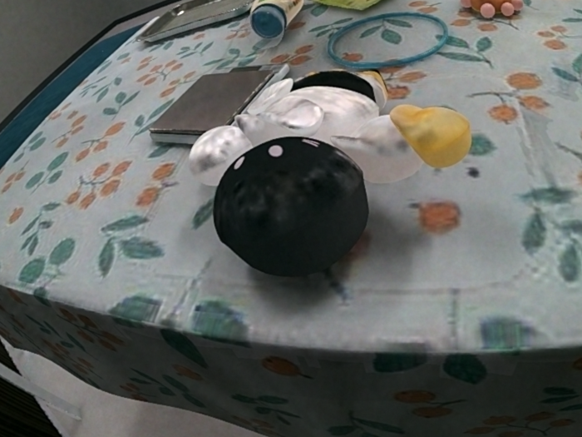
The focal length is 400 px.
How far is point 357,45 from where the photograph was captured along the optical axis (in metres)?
0.39

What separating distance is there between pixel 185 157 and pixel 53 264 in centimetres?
15.2

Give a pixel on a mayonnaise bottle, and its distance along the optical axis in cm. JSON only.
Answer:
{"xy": [263, 33], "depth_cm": 43.8}

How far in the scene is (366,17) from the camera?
0.43 m

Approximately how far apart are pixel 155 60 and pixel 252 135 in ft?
1.46

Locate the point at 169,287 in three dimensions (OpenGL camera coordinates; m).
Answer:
(-0.077, -0.045, -0.244)

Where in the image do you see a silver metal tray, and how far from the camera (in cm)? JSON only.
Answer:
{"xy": [232, 3], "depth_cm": 66.4}

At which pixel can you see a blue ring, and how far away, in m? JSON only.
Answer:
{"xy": [335, 34], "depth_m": 0.411}

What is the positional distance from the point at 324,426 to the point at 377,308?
136mm

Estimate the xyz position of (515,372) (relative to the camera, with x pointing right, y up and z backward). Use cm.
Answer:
(11.0, -7.9, -16.6)

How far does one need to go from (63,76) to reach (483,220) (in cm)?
90.7

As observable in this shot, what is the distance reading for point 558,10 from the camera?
329 mm

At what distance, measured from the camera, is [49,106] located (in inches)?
24.97

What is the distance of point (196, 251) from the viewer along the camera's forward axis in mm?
257

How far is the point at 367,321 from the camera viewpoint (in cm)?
18.9

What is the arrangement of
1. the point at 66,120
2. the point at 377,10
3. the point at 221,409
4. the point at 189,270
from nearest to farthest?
the point at 189,270 → the point at 221,409 → the point at 377,10 → the point at 66,120

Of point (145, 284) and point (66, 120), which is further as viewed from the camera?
point (66, 120)

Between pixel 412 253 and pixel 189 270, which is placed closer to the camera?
pixel 412 253

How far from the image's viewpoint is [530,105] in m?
0.25

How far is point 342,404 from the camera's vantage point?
0.756 feet
